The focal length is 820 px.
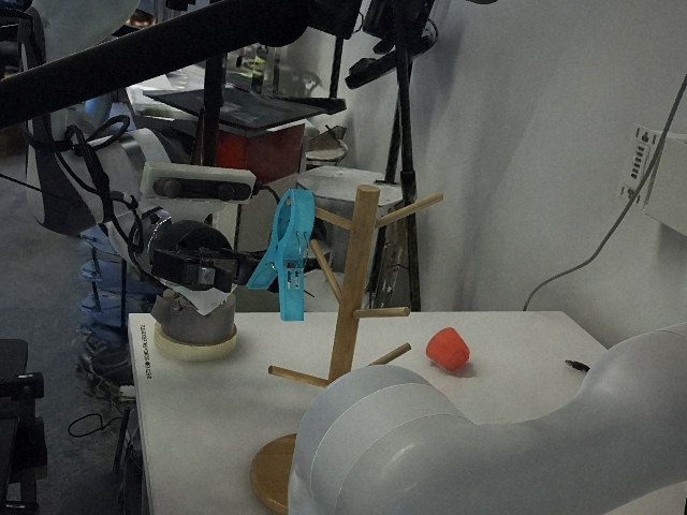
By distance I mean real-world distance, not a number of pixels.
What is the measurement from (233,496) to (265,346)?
1.139 feet

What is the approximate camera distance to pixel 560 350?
132.3 cm

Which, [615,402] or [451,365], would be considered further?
[451,365]

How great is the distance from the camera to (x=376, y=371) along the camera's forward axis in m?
0.445

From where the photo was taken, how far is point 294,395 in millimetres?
1081

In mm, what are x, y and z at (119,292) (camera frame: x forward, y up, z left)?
(2444, -105, 671)

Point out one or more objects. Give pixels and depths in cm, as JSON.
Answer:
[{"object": "beige masking tape", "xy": [175, 349], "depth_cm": 111.9}, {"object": "wooden holder", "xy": [366, 216], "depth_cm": 78.9}, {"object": "blue peg", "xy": [293, 247], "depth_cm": 75.6}, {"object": "red cup", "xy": [447, 350], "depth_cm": 118.1}]

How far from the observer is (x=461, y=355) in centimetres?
119.0

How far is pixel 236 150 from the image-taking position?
1793mm

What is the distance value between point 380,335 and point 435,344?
0.118 meters

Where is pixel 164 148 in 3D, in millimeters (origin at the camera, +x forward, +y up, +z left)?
(982, 131, 215)

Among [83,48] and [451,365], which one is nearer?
[83,48]

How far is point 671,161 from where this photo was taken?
112.9cm

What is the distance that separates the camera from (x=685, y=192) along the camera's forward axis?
1.104 meters

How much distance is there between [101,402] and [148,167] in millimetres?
1569

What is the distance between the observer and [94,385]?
2.298 meters

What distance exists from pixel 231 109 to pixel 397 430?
1.518 metres

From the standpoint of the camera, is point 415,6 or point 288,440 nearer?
point 288,440
